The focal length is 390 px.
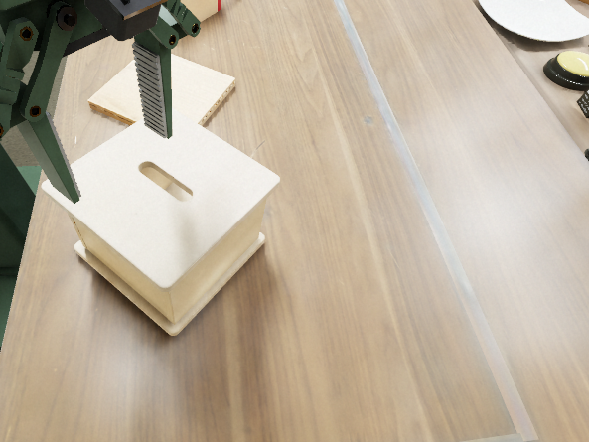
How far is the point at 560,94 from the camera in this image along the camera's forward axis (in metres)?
0.783

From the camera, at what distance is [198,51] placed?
0.625 m

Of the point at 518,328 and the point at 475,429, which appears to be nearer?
the point at 475,429

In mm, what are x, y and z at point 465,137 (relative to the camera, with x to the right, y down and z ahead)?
(236, -118, 602)

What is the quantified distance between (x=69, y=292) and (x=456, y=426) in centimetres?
39.7

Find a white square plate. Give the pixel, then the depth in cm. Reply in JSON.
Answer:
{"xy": [543, 21], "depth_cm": 91.2}

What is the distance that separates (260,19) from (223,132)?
0.932ft

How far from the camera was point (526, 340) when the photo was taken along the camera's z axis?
441 millimetres

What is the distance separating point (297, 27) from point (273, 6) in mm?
73

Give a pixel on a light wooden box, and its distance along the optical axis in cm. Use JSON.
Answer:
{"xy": [165, 258], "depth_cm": 29.3}

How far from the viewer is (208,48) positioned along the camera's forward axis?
0.633 metres

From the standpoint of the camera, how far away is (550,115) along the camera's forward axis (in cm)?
65.8

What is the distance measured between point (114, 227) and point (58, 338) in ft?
0.488

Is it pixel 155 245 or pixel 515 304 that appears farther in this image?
pixel 515 304

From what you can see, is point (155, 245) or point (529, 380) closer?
point (155, 245)

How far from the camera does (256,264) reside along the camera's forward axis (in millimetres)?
435

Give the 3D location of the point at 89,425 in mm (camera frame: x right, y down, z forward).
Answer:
(-181, 180, 321)

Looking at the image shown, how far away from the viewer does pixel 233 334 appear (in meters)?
0.388

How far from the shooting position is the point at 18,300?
36.6 centimetres
